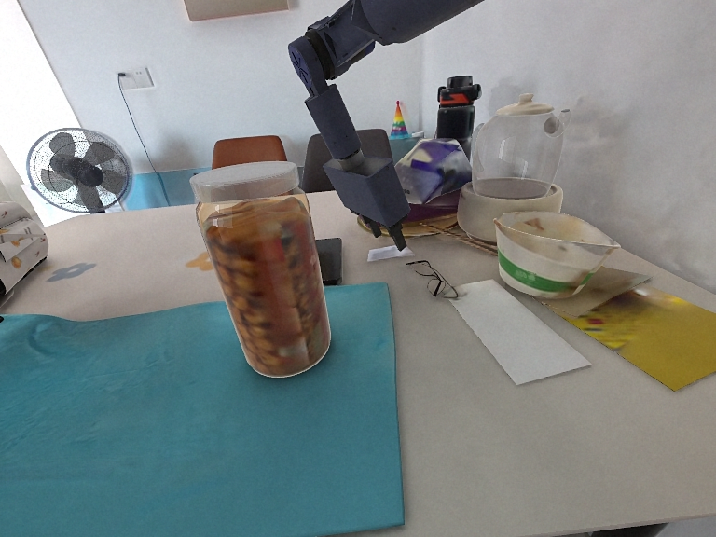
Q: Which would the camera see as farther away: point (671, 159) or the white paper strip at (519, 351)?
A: point (671, 159)
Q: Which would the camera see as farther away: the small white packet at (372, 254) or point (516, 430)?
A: small white packet at (372, 254)
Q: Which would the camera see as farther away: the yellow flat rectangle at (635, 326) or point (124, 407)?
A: yellow flat rectangle at (635, 326)
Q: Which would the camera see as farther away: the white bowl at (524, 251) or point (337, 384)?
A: white bowl at (524, 251)
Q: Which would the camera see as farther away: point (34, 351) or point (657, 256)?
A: point (657, 256)
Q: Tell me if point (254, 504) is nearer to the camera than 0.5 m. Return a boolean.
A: true
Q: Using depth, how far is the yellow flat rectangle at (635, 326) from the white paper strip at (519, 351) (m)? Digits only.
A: 0.147
